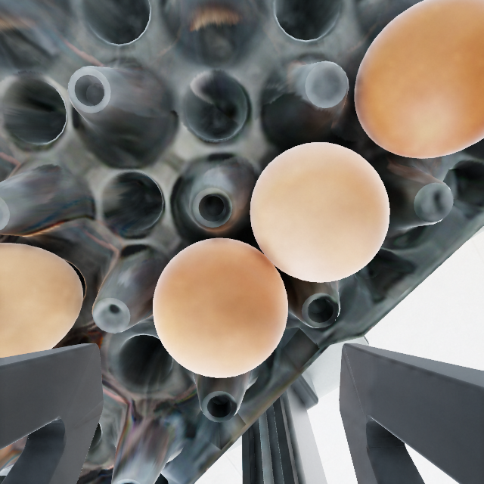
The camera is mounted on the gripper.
[request] I need to point straight at the egg at pixel column 311, row 213. How much left/right, how much up/down?
[A] right: 1.9 centimeters and down: 3.1 centimeters
[B] right: 1.9 centimeters and up: 3.1 centimeters
[reply] B
[request] how far do I still have to push forward to be even with the egg at pixel column 311, row 213
[reply] 1.4 centimeters.
[request] What's the lateral misalignment of the spot at column 244, row 69 relative to the jaws?
[reply] Right: 0.5 centimeters.
[request] How far ahead of your fingertips is the spot at column 201, row 168, counting only the way the gripper faces?
[A] 11.6 centimeters
[B] 5.7 centimeters
[reply] B
[request] To center the spot at column 201, row 168 on the gripper's axis, what sideways and vertical motion is required?
[A] left: 1.0 centimeters and up: 4.1 centimeters
[B] left: 1.0 centimeters and down: 4.1 centimeters
[reply] A
[request] Is the spot at column 111, row 174 positioned less than 20 centimeters from the arm's fingertips?
[A] No
[B] Yes
[reply] B
